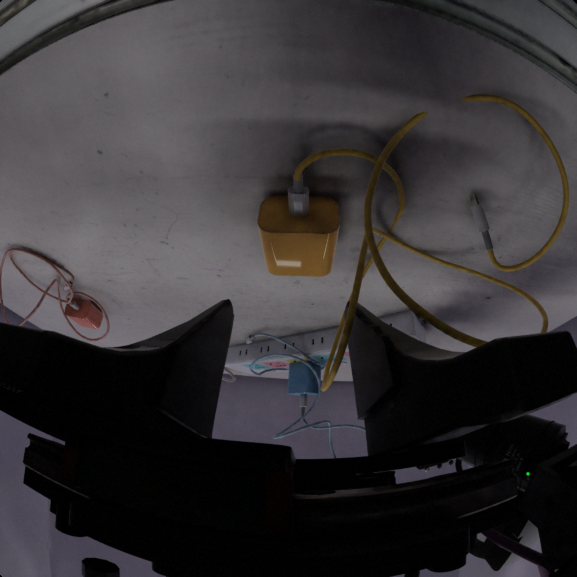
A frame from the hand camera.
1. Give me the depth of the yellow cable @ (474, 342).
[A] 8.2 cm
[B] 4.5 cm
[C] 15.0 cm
A
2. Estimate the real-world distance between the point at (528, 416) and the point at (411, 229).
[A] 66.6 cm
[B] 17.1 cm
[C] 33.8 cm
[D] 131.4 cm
B
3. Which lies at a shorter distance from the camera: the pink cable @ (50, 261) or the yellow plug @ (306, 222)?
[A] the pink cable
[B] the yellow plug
B
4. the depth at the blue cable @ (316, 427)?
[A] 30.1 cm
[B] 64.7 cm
A
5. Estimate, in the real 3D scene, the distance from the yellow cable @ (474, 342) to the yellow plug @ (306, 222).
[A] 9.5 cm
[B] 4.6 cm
A
